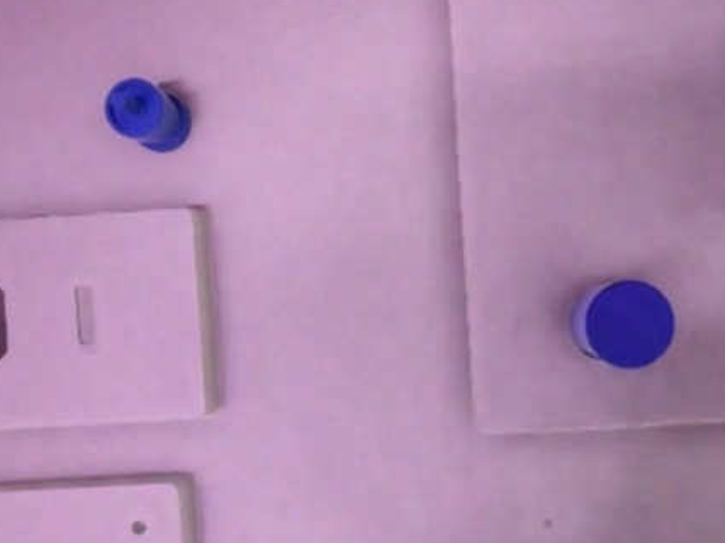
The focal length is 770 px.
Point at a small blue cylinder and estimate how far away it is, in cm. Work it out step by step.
Pixel: (143, 107)
Edges: (135, 140), (160, 90)
Apparent span = sqrt((160 - 135)**2 + (140 - 90)**2) = 56 px
Actual span ~ 1.3 cm
Depth = focal length * actual span / apparent span = 770 * 1.3 / 56 = 17.9 cm
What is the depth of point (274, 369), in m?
0.19
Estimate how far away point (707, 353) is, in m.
0.17
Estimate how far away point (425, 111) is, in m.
0.19
